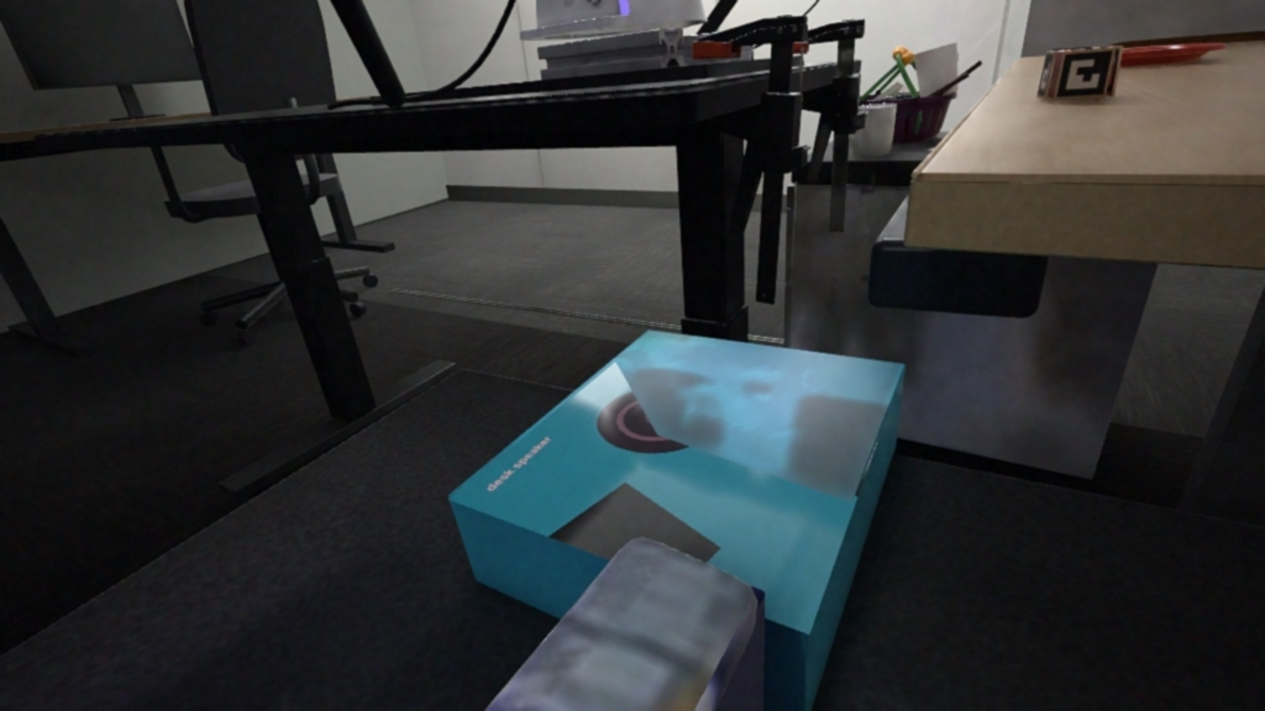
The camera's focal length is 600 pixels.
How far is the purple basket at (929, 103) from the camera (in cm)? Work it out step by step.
Real span ≈ 15.5 cm
Edge pixels: (880, 78), (939, 131)
Apparent span = √((939 - 880)² + (131 - 78)²) = 79 px
Depth = focal length × real span / apparent span = 600 × 15.5 / 79 = 117.7 cm
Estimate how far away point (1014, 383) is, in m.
1.028
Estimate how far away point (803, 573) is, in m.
0.167
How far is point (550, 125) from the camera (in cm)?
47.2
